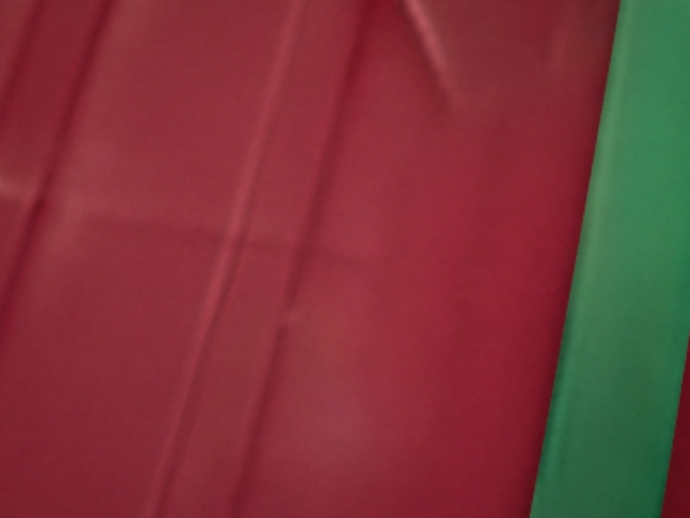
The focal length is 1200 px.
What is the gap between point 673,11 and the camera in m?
0.174

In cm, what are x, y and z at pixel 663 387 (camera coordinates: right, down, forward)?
(4.3, 1.7, 15.8)

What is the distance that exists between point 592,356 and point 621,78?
42 millimetres

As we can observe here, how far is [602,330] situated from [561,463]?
19 mm

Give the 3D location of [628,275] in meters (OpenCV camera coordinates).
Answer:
(0.039, 0.002, 0.163)

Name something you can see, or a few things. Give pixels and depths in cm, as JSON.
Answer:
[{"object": "green strip", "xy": [618, 254], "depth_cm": 16.4}]

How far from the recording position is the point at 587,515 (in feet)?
0.503

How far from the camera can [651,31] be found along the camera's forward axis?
0.173 metres

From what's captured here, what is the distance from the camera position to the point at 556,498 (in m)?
0.154

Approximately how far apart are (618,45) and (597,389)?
2.02 inches

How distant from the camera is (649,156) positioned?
0.550ft

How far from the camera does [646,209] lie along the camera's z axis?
0.542ft

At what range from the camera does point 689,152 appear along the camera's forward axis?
16.7 centimetres

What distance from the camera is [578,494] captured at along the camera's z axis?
0.154 meters
